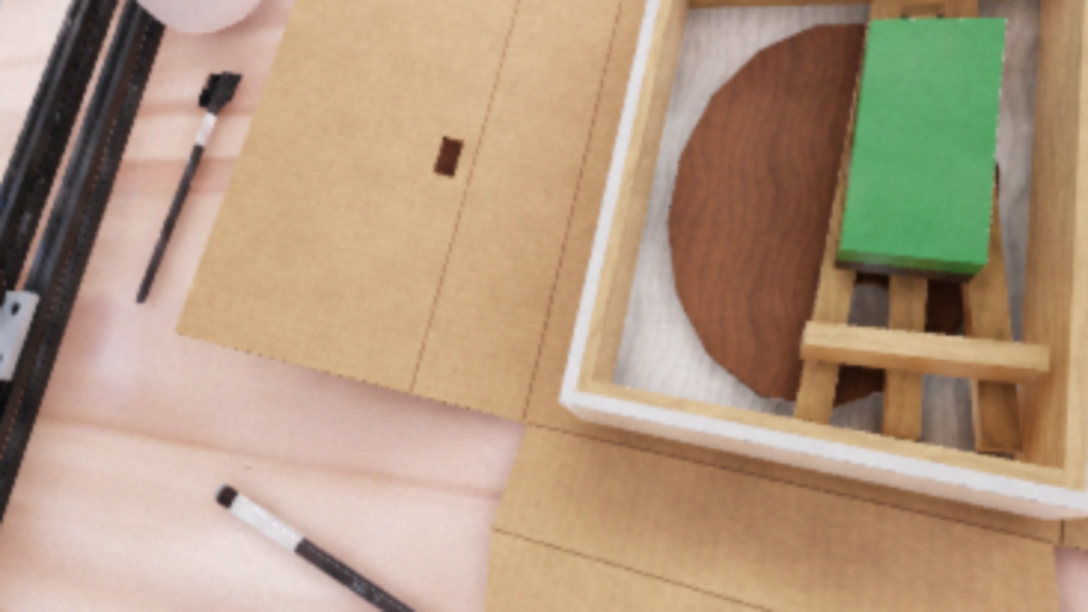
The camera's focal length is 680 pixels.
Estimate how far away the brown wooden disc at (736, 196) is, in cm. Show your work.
True span ≈ 6.1 cm
Opposite edges: (674, 185), (831, 214)
Apparent span = sqrt((831 - 674)^2 + (214 - 185)^2) = 160 px
Distance = focal length * true span / apparent span = 680 * 6.1 / 160 = 25.9 cm
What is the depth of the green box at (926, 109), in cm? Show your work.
True span ≈ 9.7 cm
Opposite edges: (908, 276), (937, 17)
Apparent span = sqrt((937 - 908)^2 + (276 - 17)^2) = 261 px
Distance = focal length * true span / apparent span = 680 * 9.7 / 261 = 25.3 cm
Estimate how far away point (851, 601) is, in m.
0.22
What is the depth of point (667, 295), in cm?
28.1
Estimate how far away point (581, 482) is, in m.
0.27
